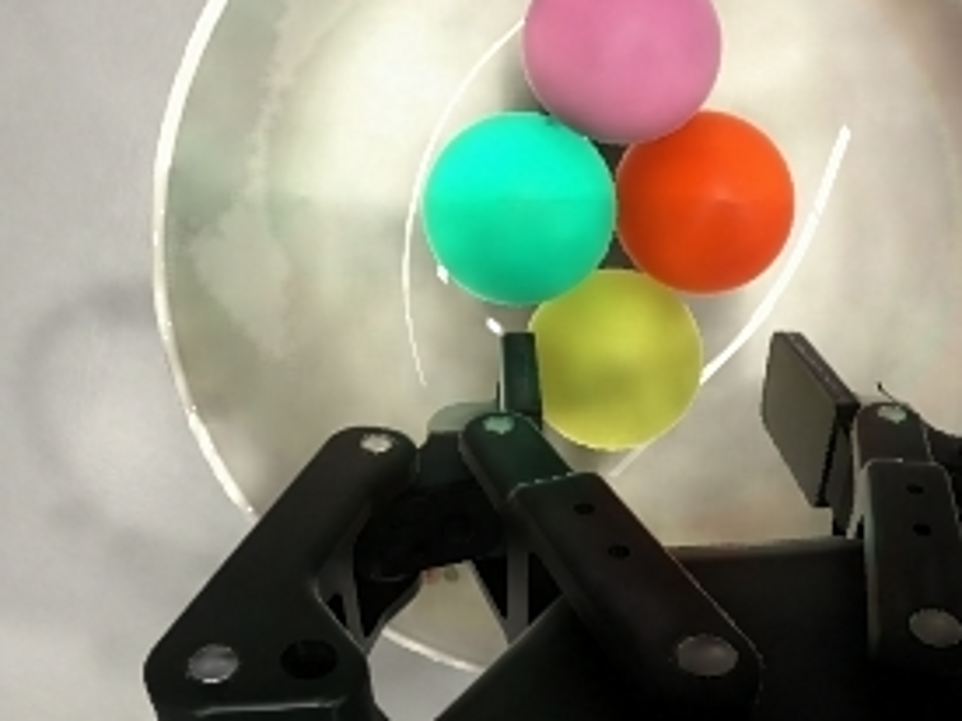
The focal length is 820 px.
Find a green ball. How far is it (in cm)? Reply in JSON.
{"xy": [540, 215], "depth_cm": 14.9}
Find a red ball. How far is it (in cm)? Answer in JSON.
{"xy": [729, 236], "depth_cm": 15.5}
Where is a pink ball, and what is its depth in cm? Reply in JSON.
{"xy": [603, 64], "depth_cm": 13.9}
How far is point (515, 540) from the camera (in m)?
0.101
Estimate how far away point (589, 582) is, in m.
0.082
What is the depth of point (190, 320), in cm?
12.8
